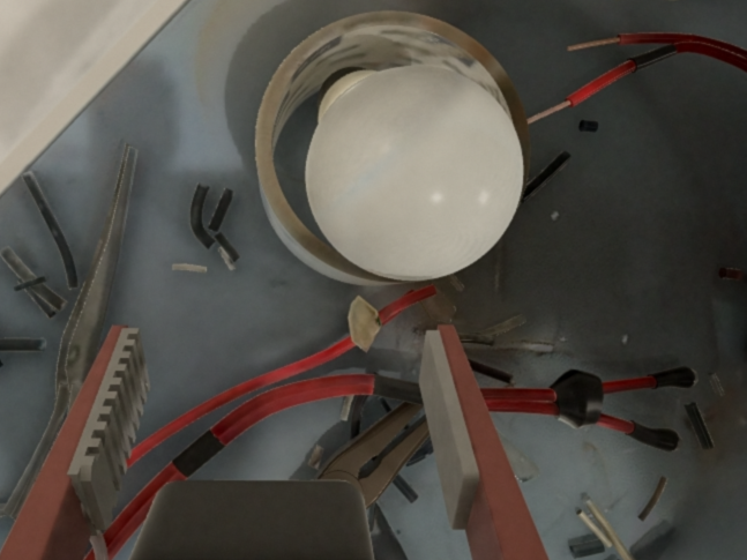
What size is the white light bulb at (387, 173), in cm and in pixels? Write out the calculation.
Real size ≈ 5.4 cm
Edge pixels: (305, 173), (522, 173)
Size in pixels = 522 − 305 = 217 px
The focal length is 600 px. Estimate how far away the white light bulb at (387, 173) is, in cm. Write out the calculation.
Depth = focal length × real size / size in pixels = 600 × 5.4 / 217 = 14.9 cm
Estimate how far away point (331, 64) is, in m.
0.208
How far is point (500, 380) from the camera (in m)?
0.220
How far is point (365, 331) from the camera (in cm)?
21.1
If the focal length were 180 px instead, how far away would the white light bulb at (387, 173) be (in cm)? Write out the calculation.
Depth = focal length × real size / size in pixels = 180 × 5.4 / 217 = 4.5 cm
